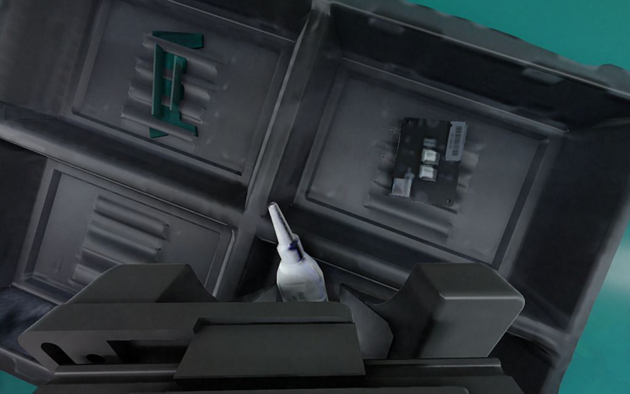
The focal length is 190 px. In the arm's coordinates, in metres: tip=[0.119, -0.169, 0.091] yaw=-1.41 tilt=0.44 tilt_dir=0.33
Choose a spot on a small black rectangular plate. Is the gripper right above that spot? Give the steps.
Small black rectangular plate: at (426, 159)
Going straight down, the gripper lands at: (308, 285)
Error right in the picture ≈ 0.092 m
Error up in the picture ≈ 0.102 m
Picture right, in the arm's axes = (cos(yaw), sin(yaw)) = (cos(-1.41), sin(-1.41)) = (0.160, -0.987)
Picture up, in the arm's axes = (-sin(yaw), cos(yaw)) = (0.987, 0.160)
Move = error right × picture right + error up × picture up = 0.092 × (0.160, -0.987) + 0.102 × (0.987, 0.160) = (0.115, -0.074) m
New position = tip + move = (0.119, -0.169) + (0.115, -0.074) = (0.234, -0.243) m
Distance to move = √(0.115² + (-0.074)²) = 0.137 m
Lined up (within 0.02 m)? 0.137 ≥ 0.02, so no
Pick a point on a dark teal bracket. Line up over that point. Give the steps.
Dark teal bracket: at (164, 114)
Going straight down, the gripper lands at: (308, 285)
Error right in the picture ≈ -0.133 m
Error up in the picture ≈ 0.147 m
Picture right, in the arm's axes = (cos(yaw), sin(yaw)) = (cos(-1.41), sin(-1.41)) = (0.160, -0.987)
Picture up, in the arm's axes = (-sin(yaw), cos(yaw)) = (0.987, 0.160)
Move = error right × picture right + error up × picture up = -0.133 × (0.160, -0.987) + 0.147 × (0.987, 0.160) = (0.124, 0.155) m
New position = tip + move = (0.119, -0.169) + (0.124, 0.155) = (0.243, -0.014) m
Distance to move = √(0.124² + 0.155²) = 0.198 m
Lined up before the move (within 0.02 m)? 0.198 ≥ 0.02, so no
